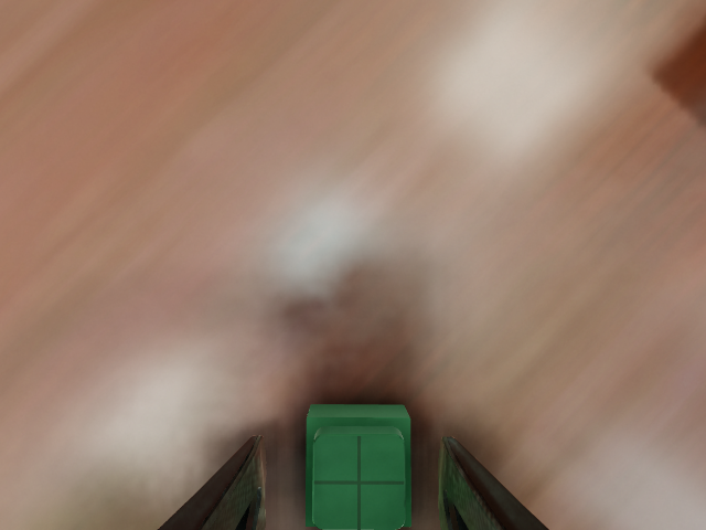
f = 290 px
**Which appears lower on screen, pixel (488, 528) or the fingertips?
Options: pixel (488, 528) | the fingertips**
pixel (488, 528)

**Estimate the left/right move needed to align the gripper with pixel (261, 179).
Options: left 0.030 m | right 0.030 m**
left 0.030 m

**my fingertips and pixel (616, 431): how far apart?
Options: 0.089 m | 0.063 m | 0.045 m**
0.089 m

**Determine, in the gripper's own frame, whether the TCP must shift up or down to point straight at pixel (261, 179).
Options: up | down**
up

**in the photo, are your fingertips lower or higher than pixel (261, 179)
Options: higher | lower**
lower

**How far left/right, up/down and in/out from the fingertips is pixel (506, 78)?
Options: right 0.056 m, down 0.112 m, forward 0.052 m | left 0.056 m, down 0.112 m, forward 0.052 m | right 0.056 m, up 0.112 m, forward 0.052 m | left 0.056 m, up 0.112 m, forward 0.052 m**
right 0.056 m, up 0.112 m, forward 0.052 m

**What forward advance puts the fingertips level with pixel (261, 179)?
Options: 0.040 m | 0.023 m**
0.040 m

